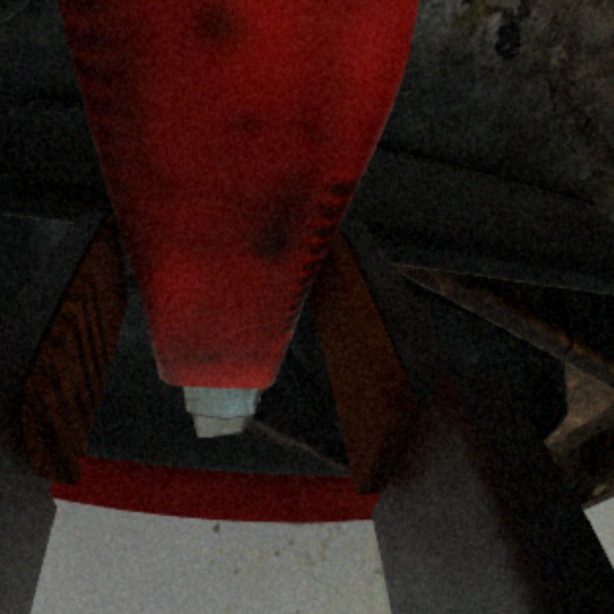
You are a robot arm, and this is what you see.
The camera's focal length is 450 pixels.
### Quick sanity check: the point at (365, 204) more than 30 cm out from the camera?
No.

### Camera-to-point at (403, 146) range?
About 28.1 cm.

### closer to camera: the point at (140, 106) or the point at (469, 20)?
The point at (140, 106).

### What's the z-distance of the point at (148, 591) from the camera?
About 37.5 cm.

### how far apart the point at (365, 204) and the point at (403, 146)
About 11.0 cm.

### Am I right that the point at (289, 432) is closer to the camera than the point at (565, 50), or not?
No.

